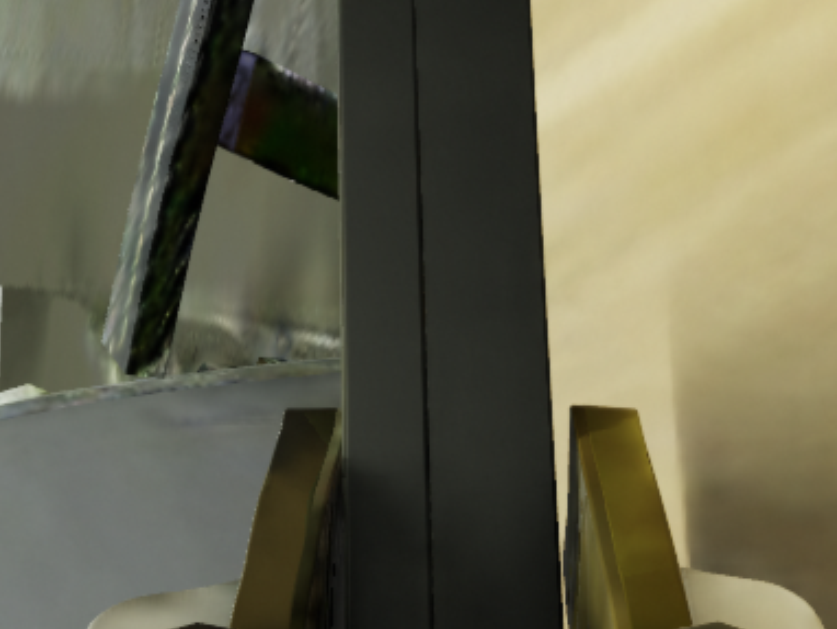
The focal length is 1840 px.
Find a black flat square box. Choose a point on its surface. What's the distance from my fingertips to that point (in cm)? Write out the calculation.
Where the fingertips would meet: pixel (456, 487), depth: about 19.1 cm
Black flat square box: pixel (474, 509), depth: about 17.6 cm
Ahead = object depth - fingertip depth = 17.6 - 19.1 = -1.5 cm
Right of the fingertips: about 0.2 cm
Down from the fingertips: about 0.0 cm
Total distance = sqrt(ahead^2 + right^2 + down^2) = sqrt((-1.5)^2 + 0.2^2 + 0.0^2) = 1.5 cm
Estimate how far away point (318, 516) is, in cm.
16.7
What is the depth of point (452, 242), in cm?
18.5
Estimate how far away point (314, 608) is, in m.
0.160
